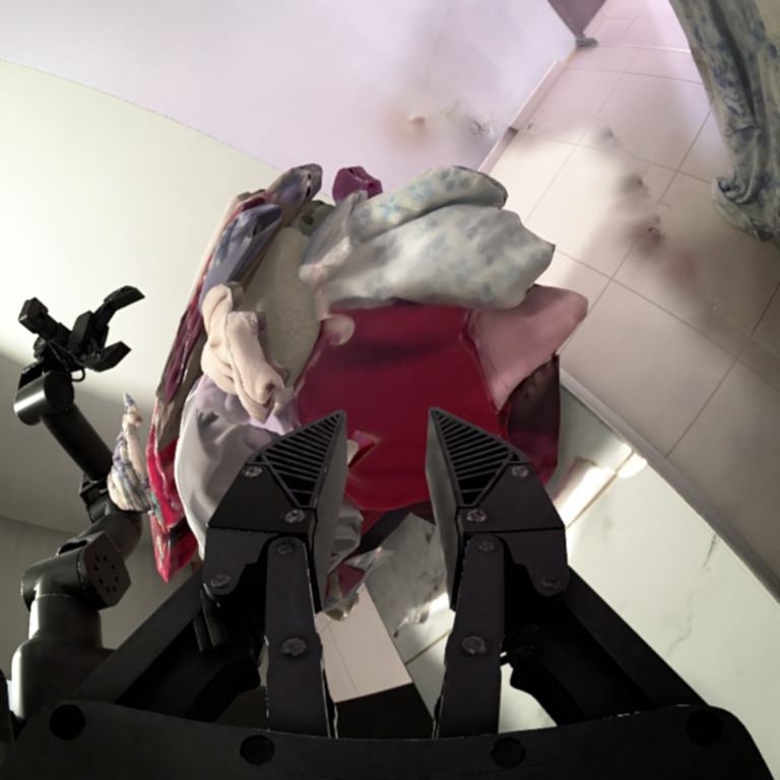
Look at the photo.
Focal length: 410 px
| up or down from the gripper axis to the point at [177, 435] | down |
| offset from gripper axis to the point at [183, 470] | left 5.8 inches and down 2.7 inches |
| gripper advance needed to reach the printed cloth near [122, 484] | 7.3 inches |
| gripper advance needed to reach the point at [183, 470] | 3.5 inches |
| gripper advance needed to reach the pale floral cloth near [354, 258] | 7.4 inches |
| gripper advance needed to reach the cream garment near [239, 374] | 4.3 inches |
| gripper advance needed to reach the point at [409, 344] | 5.8 inches |
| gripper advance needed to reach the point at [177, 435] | 9.0 inches |
